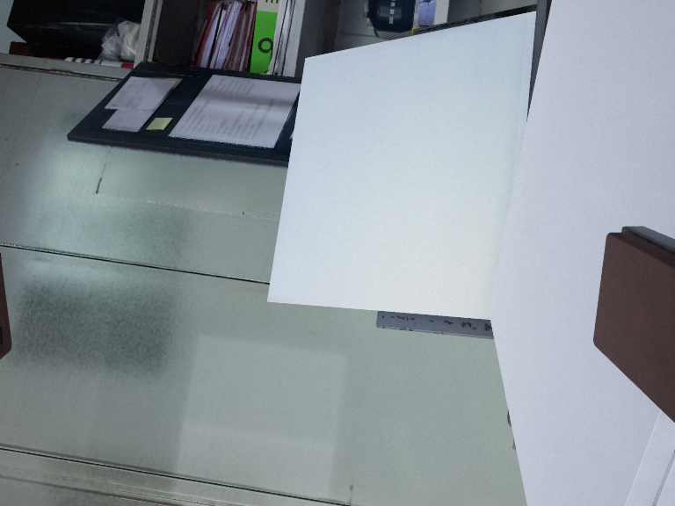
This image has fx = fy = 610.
1. how far away is the spot at (462, 422) from the camera in this shot
Answer in meters. Answer in JSON.
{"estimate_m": 1.27}
2. Given the spot at (597, 220) and the spot at (16, 23), return the one closer to the camera. Answer in JSON.
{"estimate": "spot at (597, 220)"}
3. nearer the camera? the spot at (284, 35) or the spot at (267, 152)
Answer in JSON.
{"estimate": "spot at (267, 152)"}
